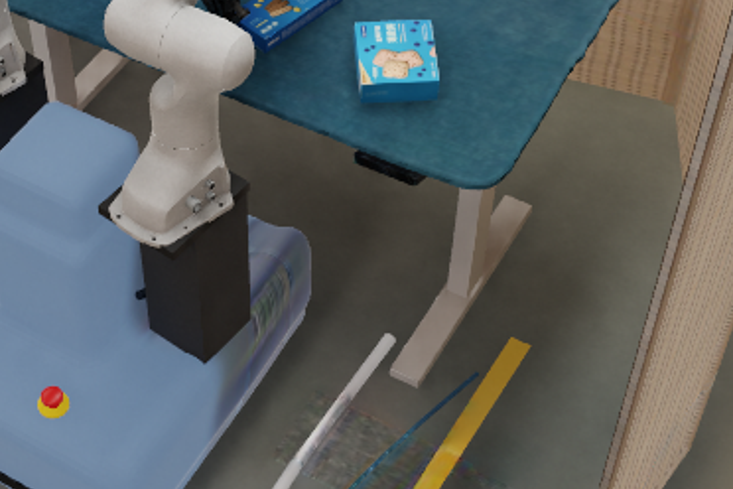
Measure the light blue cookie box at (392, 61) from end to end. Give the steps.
True size ≈ 14.9 cm
Endpoints: (355, 63), (437, 59)
Size in pixels = sqrt((437 - 355)^2 + (63 - 59)^2) = 82 px
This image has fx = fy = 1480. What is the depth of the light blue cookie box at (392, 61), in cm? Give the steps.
Distance from the camera = focal length * true size / size in pixels = 1480 * 14.9 / 82 = 268.9 cm
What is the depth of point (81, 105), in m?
3.75
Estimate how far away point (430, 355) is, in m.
3.18
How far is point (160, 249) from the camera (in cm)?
247.1
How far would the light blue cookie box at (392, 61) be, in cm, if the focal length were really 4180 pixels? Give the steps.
Distance from the camera = focal length * true size / size in pixels = 4180 * 14.9 / 82 = 759.5 cm
